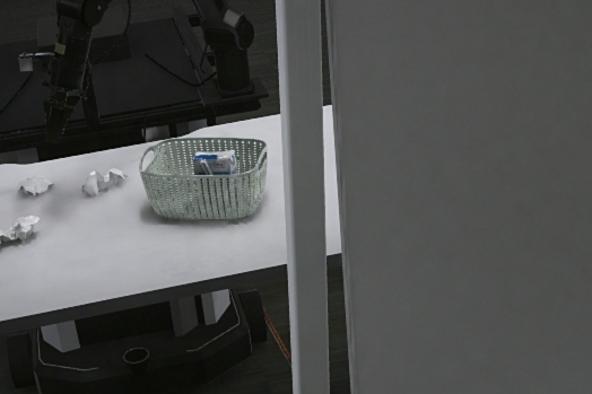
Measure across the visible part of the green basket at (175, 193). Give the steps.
Real span: about 21.3 cm
Opposite edges: (142, 179), (266, 179)
Span in pixels = 266 - 142 = 124 px
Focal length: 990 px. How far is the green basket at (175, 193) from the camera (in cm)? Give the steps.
Distance from the camera = focal length * real span / span in pixels = 990 * 21.3 / 124 = 170.1 cm
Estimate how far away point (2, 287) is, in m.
1.58
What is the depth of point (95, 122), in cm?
216.1
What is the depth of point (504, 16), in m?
0.67
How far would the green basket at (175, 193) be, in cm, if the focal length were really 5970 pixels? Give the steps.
Distance from the camera = focal length * real span / span in pixels = 5970 * 21.3 / 124 = 1025.5 cm
